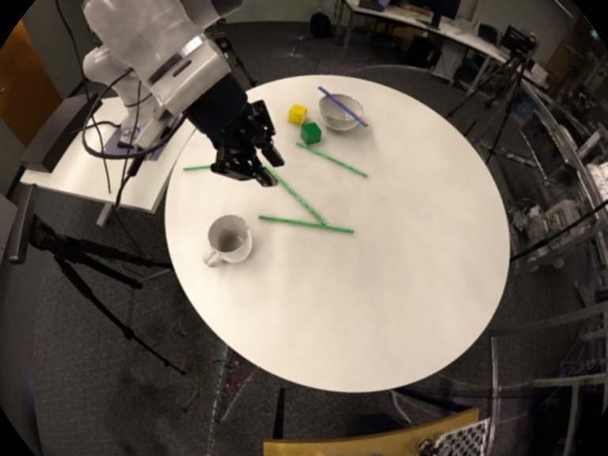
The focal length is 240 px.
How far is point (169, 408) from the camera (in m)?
0.920
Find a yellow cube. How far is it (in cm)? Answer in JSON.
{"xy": [298, 116], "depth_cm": 75.2}
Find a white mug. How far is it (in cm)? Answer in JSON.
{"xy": [234, 233], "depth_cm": 58.2}
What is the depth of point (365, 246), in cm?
61.0
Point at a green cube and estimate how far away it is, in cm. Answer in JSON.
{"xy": [312, 131], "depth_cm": 71.0}
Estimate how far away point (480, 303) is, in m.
0.555
